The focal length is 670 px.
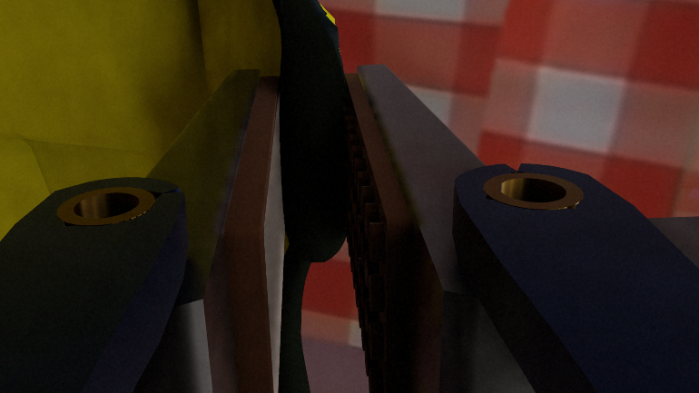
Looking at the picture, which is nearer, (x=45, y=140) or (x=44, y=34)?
(x=44, y=34)

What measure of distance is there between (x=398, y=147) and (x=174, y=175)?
21mm

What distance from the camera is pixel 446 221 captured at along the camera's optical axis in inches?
1.96

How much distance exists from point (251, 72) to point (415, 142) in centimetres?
3.9

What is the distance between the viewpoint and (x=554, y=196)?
44 mm

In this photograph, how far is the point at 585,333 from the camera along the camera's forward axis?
29 millimetres

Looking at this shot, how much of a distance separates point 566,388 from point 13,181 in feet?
0.732

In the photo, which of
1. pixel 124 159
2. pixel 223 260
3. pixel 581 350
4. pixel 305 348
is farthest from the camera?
pixel 305 348

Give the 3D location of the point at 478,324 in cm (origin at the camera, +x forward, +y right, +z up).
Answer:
(4.1, 0.8, -0.8)

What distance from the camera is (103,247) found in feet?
0.119

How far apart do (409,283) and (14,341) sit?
3.2cm

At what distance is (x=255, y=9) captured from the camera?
4.34 inches

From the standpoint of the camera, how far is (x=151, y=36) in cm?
16.4

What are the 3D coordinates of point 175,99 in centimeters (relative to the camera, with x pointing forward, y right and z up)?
(17.6, -4.6, 2.6)

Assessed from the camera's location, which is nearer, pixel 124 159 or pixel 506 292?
pixel 506 292

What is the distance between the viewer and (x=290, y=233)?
9.3cm

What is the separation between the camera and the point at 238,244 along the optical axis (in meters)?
0.051

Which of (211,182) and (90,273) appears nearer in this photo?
(90,273)

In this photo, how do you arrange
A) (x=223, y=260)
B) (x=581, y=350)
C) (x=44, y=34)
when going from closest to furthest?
1. (x=581, y=350)
2. (x=223, y=260)
3. (x=44, y=34)

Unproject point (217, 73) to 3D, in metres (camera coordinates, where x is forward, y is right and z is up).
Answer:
(0.137, -0.027, 0.025)

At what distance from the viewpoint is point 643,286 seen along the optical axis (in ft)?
0.106
